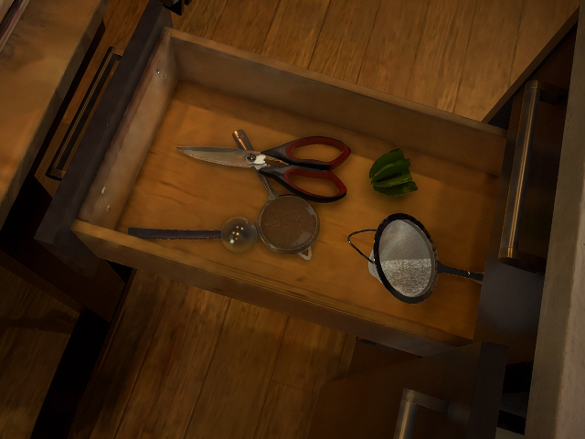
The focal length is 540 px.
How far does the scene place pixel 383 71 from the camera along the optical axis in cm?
147.6

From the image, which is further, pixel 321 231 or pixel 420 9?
pixel 420 9

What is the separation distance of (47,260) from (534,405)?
538mm

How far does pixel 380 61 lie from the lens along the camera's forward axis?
1486 mm

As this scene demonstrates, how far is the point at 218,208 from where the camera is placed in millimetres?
660

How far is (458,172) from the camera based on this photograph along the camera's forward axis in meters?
0.706

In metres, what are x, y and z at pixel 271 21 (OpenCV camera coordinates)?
(-0.060, -0.549, 1.495)

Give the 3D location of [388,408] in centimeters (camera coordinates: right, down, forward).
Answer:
(9.6, 19.0, 54.2)

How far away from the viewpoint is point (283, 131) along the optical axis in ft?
2.303

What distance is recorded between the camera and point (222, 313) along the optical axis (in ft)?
3.995

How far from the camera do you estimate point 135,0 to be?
1474 mm

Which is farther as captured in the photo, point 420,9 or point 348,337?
point 420,9

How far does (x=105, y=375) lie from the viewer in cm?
115.0

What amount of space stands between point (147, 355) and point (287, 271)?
0.656 m

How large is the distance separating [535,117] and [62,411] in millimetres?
905

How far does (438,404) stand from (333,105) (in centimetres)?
40.0

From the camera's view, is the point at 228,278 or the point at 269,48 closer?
the point at 228,278
